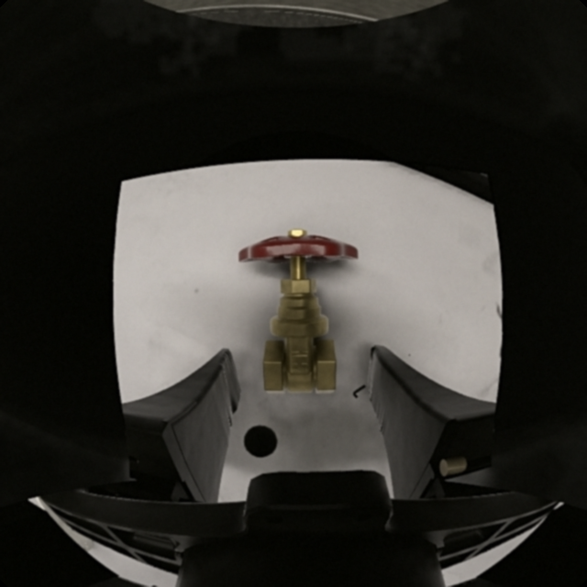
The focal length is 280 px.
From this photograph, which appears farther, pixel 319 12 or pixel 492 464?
pixel 319 12

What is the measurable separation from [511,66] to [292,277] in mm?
114

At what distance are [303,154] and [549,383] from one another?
24mm

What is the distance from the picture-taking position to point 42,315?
0.015 metres

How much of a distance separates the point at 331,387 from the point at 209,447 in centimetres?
5.7

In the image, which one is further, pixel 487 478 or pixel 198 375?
pixel 198 375

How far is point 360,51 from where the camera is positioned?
0.012m

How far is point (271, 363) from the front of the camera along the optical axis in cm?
11.6

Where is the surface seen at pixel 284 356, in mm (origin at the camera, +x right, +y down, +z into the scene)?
(-4, 27, 120)

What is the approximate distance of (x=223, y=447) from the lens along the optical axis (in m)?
0.093

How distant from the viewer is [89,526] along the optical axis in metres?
0.043

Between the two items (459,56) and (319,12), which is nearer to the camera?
(459,56)

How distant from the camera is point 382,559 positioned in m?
0.028

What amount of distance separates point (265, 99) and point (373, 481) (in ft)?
0.142

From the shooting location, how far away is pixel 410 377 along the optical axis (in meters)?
0.092

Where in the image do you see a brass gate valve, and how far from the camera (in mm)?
(297,323), 113 mm

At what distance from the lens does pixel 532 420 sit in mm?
14

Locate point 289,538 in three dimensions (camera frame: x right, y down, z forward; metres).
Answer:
(-0.001, 0.038, 0.032)
